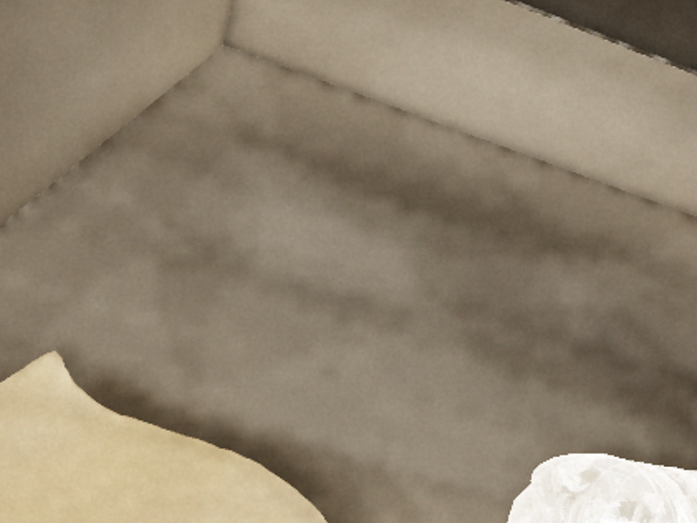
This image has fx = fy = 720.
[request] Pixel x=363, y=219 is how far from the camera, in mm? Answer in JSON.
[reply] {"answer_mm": 410}
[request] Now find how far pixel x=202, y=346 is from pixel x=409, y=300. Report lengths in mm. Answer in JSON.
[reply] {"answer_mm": 109}
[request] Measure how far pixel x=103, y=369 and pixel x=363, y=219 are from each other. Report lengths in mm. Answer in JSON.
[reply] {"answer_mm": 180}
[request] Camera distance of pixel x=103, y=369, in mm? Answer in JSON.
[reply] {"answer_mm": 271}
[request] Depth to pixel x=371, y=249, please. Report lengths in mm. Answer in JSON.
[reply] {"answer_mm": 387}
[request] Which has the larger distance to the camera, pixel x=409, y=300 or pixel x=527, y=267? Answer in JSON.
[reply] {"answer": "pixel x=527, y=267"}
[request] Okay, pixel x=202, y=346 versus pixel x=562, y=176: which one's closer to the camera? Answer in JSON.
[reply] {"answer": "pixel x=202, y=346"}
